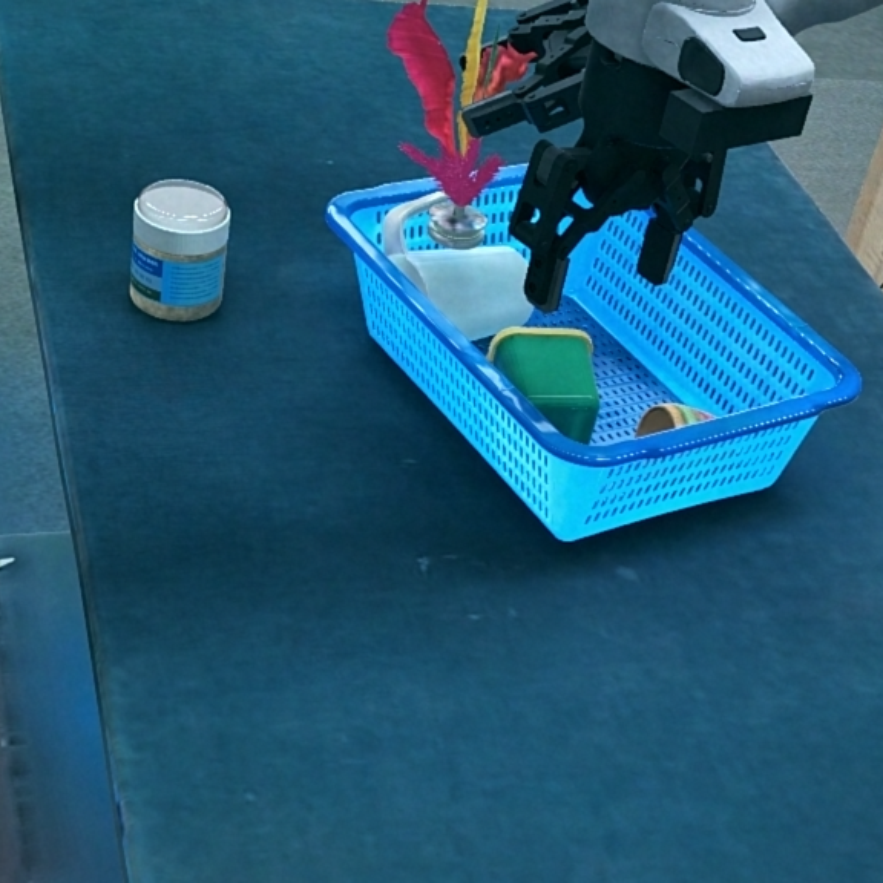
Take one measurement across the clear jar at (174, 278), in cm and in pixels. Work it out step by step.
True size ≈ 6.6 cm
Endpoints: (130, 274), (223, 283)
Apparent size = √((223 - 130)² + (283 - 274)²) = 93 px
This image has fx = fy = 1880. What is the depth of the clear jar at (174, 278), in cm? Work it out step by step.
Distance from the camera = focal length × true size / apparent size = 1880 × 6.6 / 93 = 133.4 cm
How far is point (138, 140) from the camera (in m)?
1.594
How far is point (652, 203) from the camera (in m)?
1.099
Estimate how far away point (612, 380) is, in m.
1.458
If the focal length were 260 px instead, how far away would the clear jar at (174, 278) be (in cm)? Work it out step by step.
Distance from the camera = focal length × true size / apparent size = 260 × 6.6 / 93 = 18.5 cm
